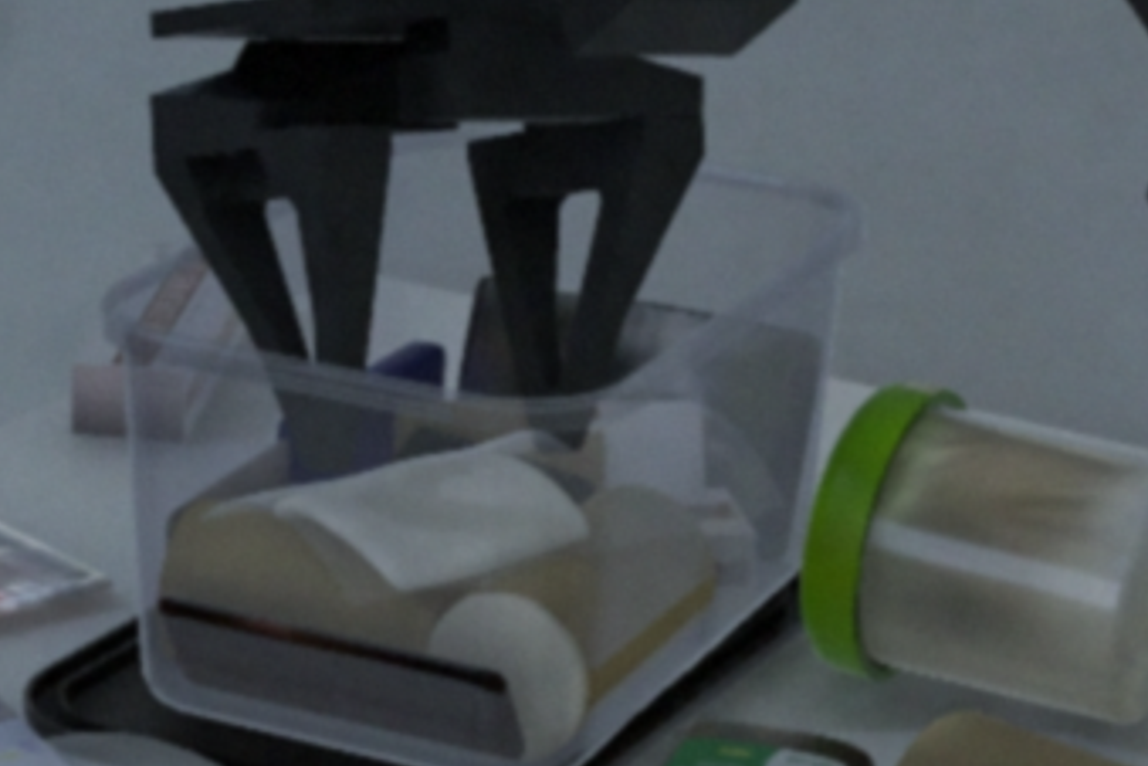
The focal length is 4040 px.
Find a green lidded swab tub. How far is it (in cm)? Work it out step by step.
Position in the image: (1105, 598)
Edges: (1002, 694), (1066, 437)
Size in pixels = sqrt((1066 - 1002)^2 + (694 - 437)^2) = 265 px
True size: about 6.1 cm
Depth = focal length * true size / size in pixels = 4040 * 6.1 / 265 = 93.0 cm
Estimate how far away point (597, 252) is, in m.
0.906
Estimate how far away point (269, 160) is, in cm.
85.1
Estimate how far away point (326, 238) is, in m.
0.848
